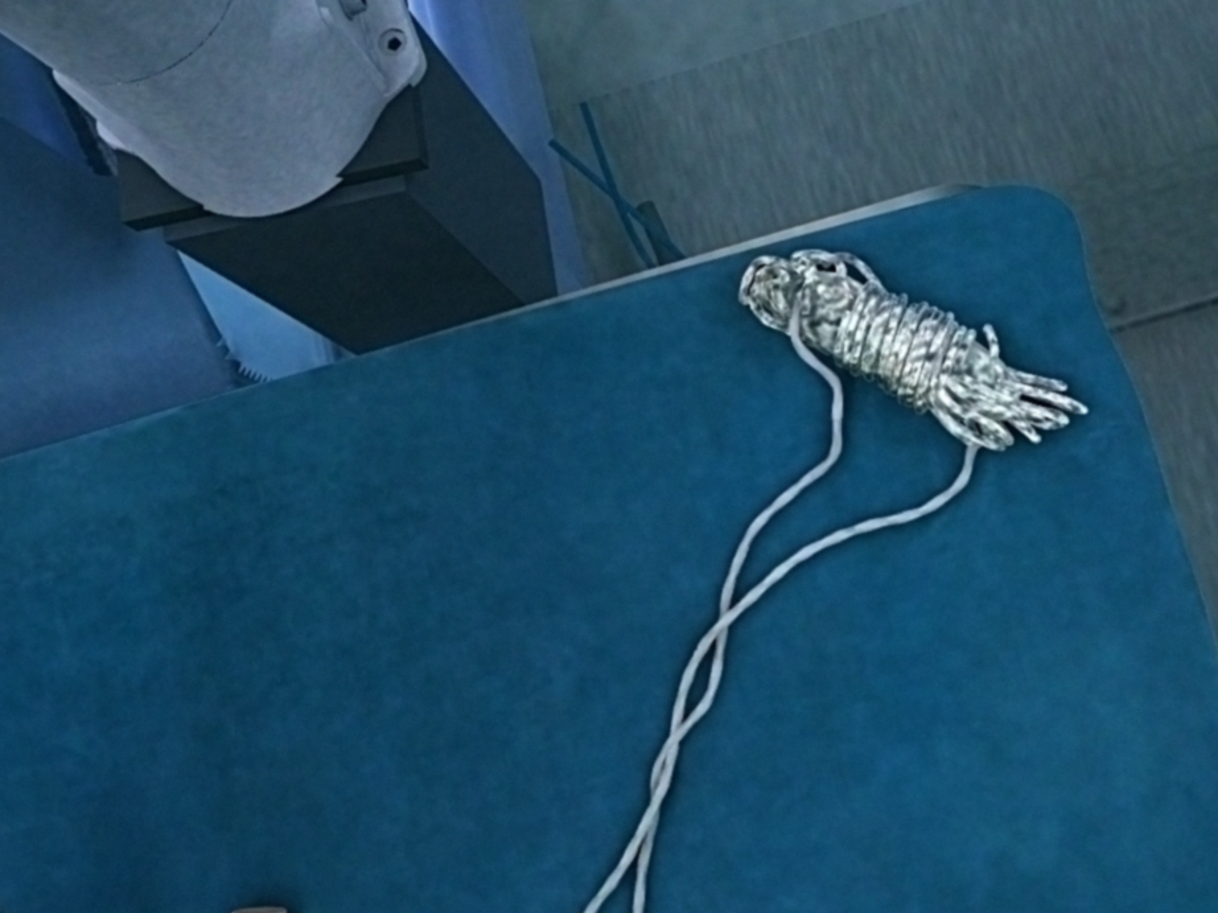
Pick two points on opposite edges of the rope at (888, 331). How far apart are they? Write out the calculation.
True span ≈ 17.7 cm
Edge pixels: (763, 256), (1052, 429)
Apparent span = √((1052 - 763)² + (429 - 256)²) = 337 px
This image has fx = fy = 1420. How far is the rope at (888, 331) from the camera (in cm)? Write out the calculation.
Depth = focal length · true span / apparent span = 1420 · 17.7 / 337 = 74.6 cm
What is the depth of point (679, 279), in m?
0.768
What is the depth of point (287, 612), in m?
0.742
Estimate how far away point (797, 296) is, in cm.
72.2
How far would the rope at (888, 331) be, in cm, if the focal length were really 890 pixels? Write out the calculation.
Depth = focal length · true span / apparent span = 890 · 17.7 / 337 = 46.7 cm
